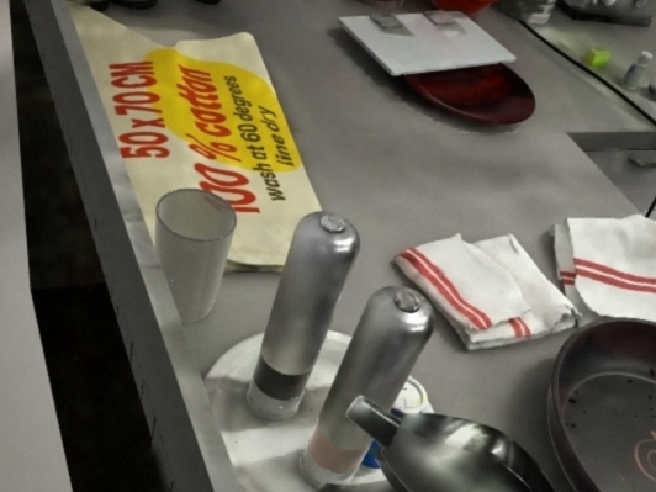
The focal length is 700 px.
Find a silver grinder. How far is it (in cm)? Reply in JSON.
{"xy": [271, 393], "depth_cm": 61.4}
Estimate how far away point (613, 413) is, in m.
0.772
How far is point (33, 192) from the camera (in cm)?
161.2
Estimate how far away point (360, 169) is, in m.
0.957
